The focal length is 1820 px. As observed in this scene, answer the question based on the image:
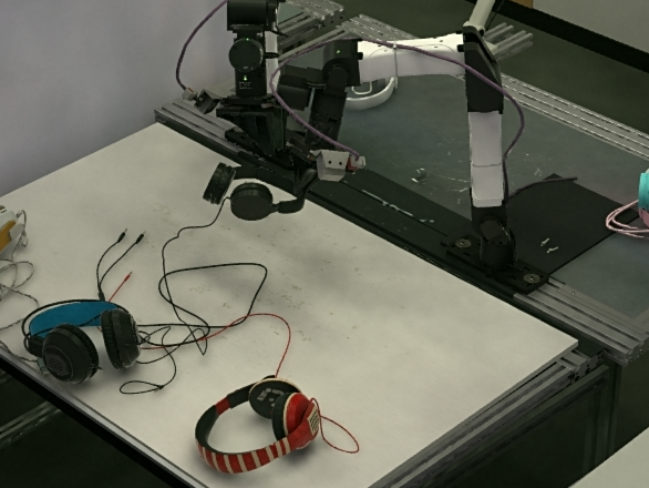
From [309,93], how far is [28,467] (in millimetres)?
1346

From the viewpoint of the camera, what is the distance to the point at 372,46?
3085mm

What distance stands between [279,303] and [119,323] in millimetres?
340

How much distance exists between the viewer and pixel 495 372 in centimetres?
306.5

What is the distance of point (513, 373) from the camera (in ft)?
10.045

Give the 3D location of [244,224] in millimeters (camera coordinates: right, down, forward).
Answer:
(-153, -37, 3455)

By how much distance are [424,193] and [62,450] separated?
110.7 centimetres

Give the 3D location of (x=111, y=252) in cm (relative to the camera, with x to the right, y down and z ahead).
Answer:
(-39.7, 1.5, 338.0)

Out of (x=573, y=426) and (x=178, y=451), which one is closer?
(x=178, y=451)

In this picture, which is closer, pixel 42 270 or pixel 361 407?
pixel 361 407

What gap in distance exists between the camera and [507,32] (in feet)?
13.564

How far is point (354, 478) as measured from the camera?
9.322 feet

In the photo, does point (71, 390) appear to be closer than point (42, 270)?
Yes

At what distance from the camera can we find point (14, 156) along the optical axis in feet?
11.820

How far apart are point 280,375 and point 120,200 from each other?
0.647 m

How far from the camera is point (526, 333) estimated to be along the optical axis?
3.156 m

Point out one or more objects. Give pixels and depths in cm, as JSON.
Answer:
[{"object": "pink headphones", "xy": [648, 220], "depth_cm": 338.4}, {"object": "black headphones", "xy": [258, 207], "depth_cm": 311.2}]

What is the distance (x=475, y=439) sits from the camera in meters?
2.967
